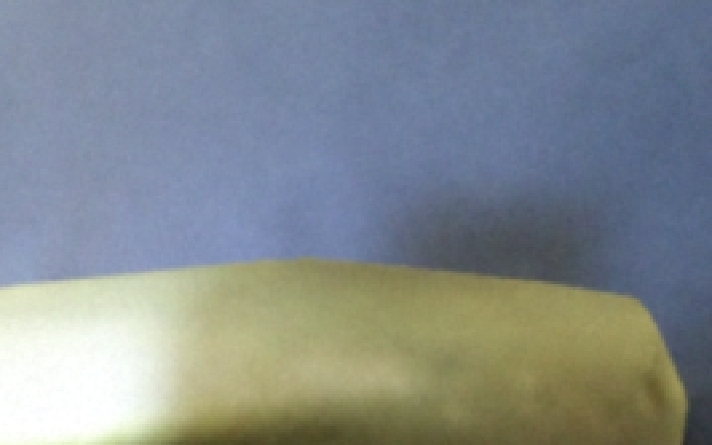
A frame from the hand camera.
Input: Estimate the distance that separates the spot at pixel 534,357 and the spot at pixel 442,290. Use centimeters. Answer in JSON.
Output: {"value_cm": 0.7}
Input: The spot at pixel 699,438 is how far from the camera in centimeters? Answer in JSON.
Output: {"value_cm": 7.8}
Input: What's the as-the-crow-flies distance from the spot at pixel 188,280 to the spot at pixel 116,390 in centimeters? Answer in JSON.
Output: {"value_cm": 1.1}
